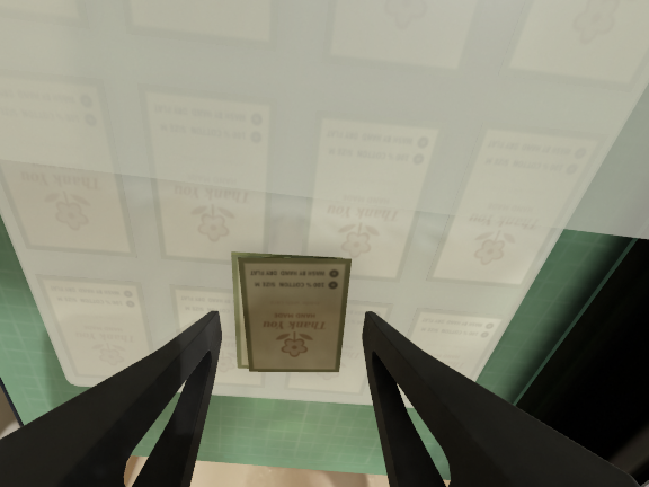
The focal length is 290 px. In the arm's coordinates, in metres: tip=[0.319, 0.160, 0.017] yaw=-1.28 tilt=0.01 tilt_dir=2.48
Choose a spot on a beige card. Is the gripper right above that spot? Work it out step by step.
Beige card: pixel (279, 291)
Going straight down, the gripper lands at: (292, 307)
Gap right in the picture ≈ -0.006 m
Gap up in the picture ≈ 0.009 m
Picture right, in the arm's axes = (cos(yaw), sin(yaw)) = (cos(-1.28), sin(-1.28)) = (0.287, -0.958)
Picture up, in the arm's axes = (-sin(yaw), cos(yaw)) = (0.958, 0.287)
Move = gap right × picture right + gap up × picture up = -0.006 × (0.287, -0.958) + 0.009 × (0.958, 0.287) = (0.007, 0.008) m
Goal = tip + move = (0.319, 0.160) + (0.007, 0.008) = (0.326, 0.168) m
Length of the move = √(0.007² + 0.008²) = 0.011 m
Lined up (within 0.02 m)? 0.011 < 0.02, so yes
